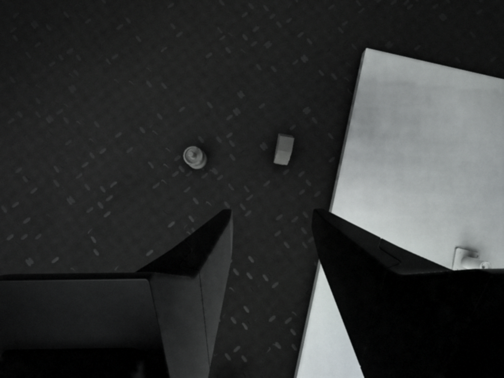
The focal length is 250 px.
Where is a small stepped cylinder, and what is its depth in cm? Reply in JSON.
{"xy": [196, 158], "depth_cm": 17.4}
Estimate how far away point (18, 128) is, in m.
0.186
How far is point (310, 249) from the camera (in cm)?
18.4
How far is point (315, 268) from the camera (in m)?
0.184
